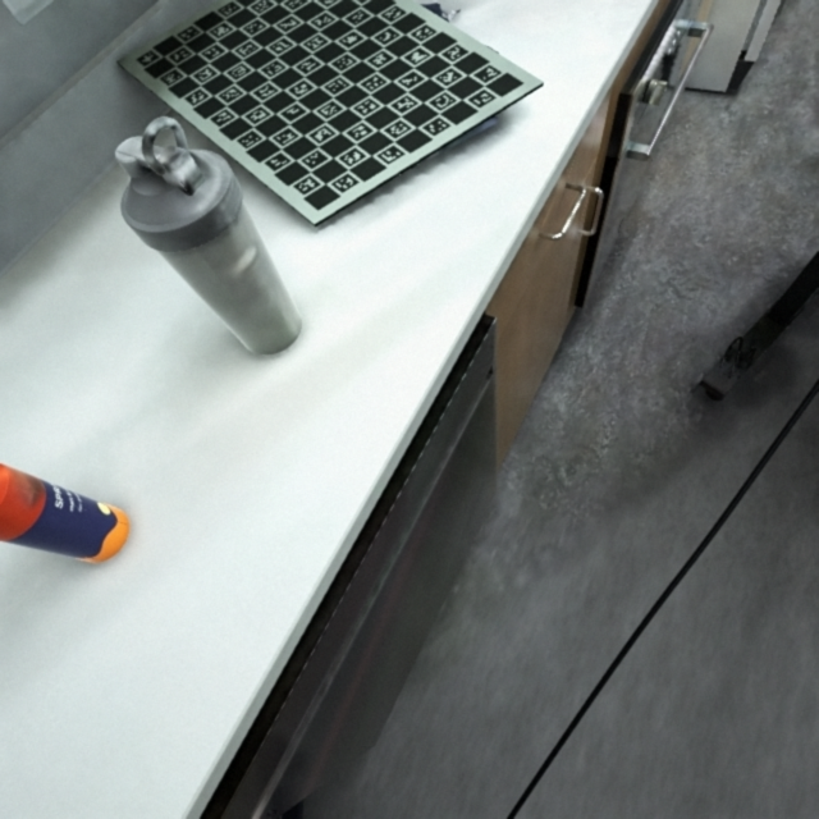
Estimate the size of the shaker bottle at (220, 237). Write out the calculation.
Real span: about 21.4 cm
Edges: (125, 140), (301, 320)
Span in the image = sqrt((301 - 125)^2 + (320 - 140)^2) = 252 px
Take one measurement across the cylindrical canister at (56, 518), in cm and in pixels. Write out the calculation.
Real span: about 5.1 cm
Edges: (44, 551), (68, 490)
Span in the image = sqrt((68 - 44)^2 + (551 - 490)^2) = 66 px
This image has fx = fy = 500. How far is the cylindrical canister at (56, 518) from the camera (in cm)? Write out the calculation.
Depth = focal length * real span / span in the image = 500 * 5.1 / 66 = 38.6 cm
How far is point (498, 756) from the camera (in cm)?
107.2
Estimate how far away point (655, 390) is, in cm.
138.0
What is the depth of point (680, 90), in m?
1.042
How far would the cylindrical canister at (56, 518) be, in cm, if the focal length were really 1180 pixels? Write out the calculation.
Depth = focal length * real span / span in the image = 1180 * 5.1 / 66 = 91.2 cm
